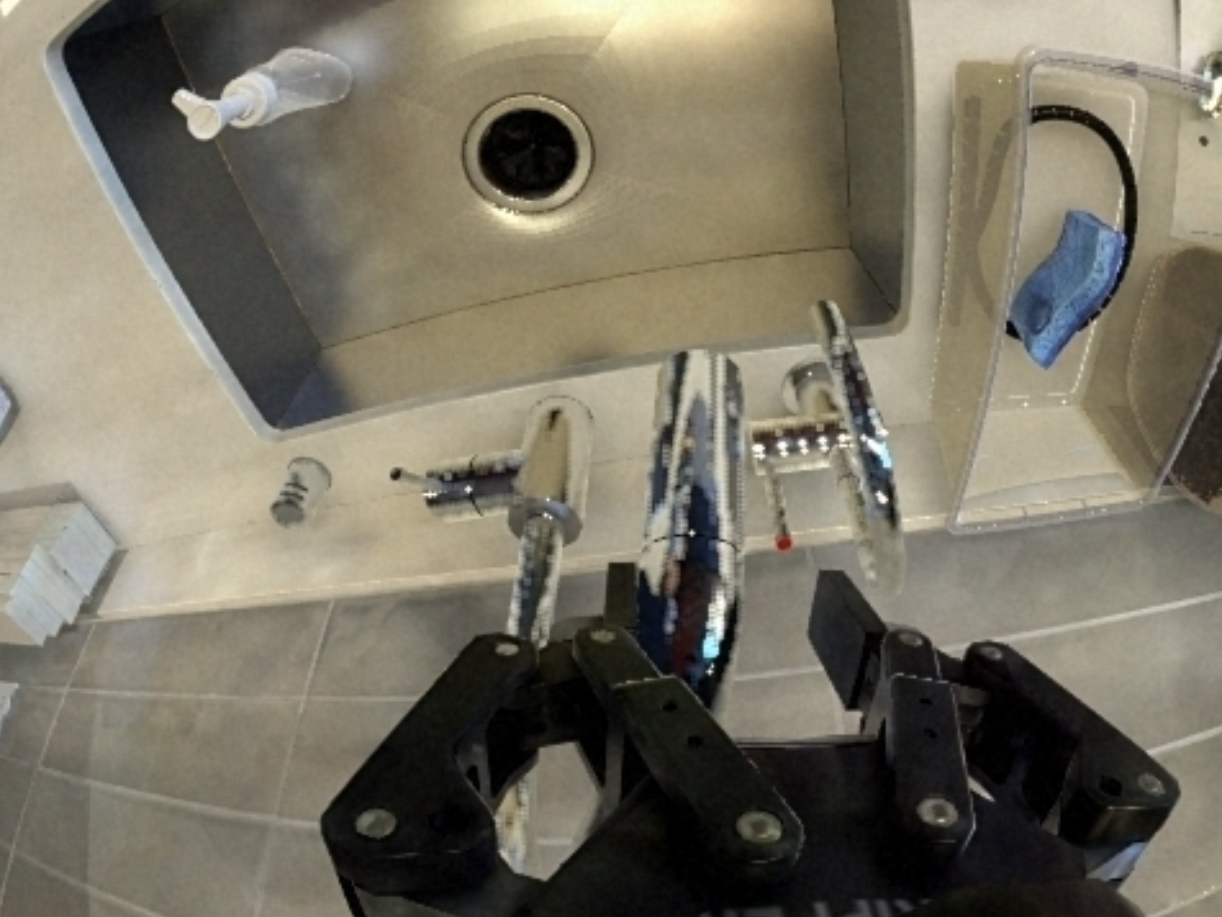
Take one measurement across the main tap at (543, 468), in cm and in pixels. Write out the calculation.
True size ≈ 8.6 cm
Edges: (472, 461), (587, 473)
Size in pixels = sqrt((587 - 472)^2 + (473 - 461)^2) = 116 px
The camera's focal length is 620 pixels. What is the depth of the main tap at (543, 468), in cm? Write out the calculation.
Depth = focal length * true size / size in pixels = 620 * 8.6 / 116 = 46.0 cm
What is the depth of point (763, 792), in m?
0.074
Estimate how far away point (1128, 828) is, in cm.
7.0
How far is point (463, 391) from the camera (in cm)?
48.3
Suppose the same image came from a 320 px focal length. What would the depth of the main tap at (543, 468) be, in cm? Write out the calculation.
Depth = focal length * true size / size in pixels = 320 * 8.6 / 116 = 23.7 cm
